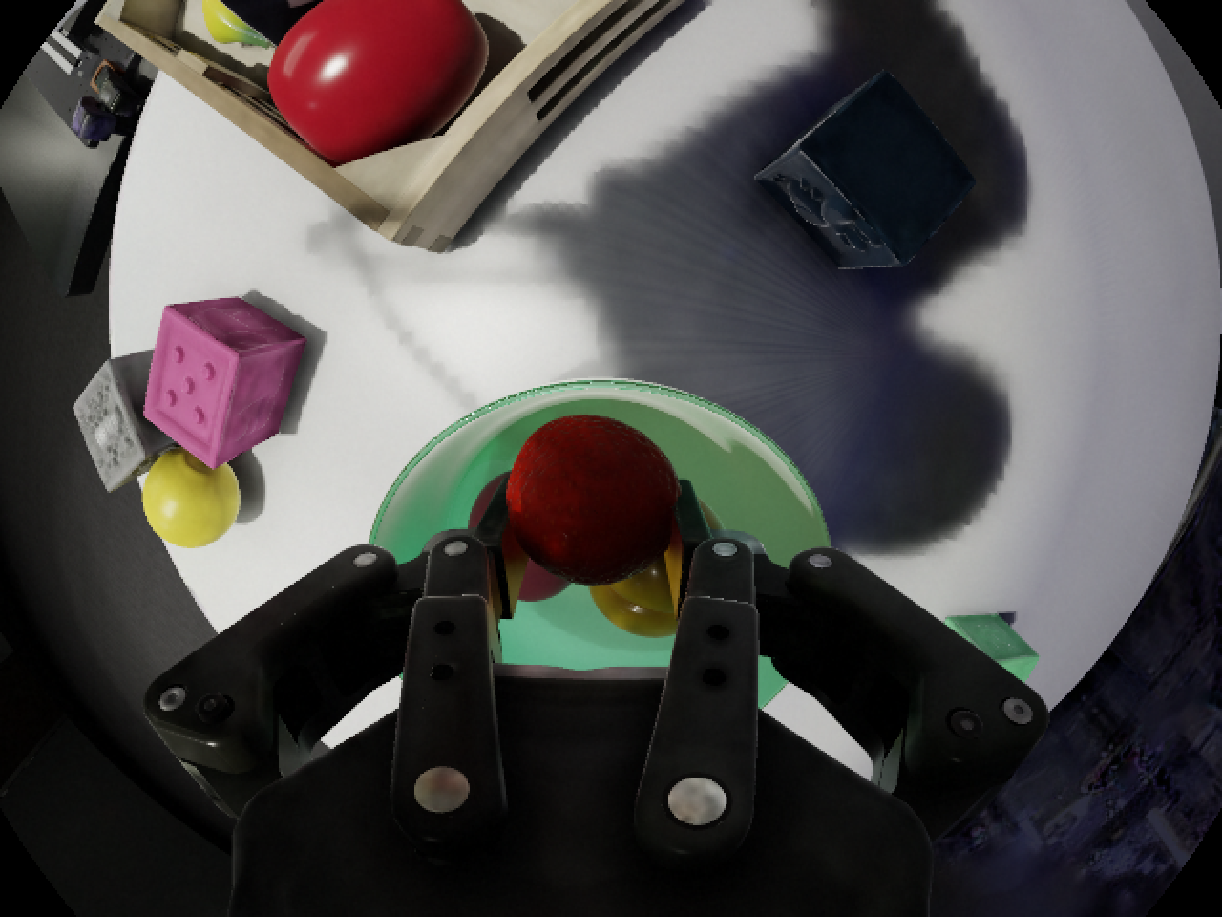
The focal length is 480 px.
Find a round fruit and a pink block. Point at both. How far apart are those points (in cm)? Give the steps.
Round fruit: pixel (560, 491), depth ≈ 10.5 cm
Pink block: pixel (218, 411), depth ≈ 15.2 cm
Difference across the image ≈ 15.2 cm
Depth difference = 15.2 − 10.5 = 4.7 cm
Distance = √(difference across the image² + depth difference²) = √(15.2² + 4.7²) = 15.9 cm
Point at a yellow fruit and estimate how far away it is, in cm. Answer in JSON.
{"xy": [191, 486], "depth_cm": 17.1}
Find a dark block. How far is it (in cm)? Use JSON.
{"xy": [875, 193], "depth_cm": 12.9}
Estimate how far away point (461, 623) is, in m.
0.064
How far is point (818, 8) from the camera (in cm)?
14.2
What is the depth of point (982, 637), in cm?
22.7
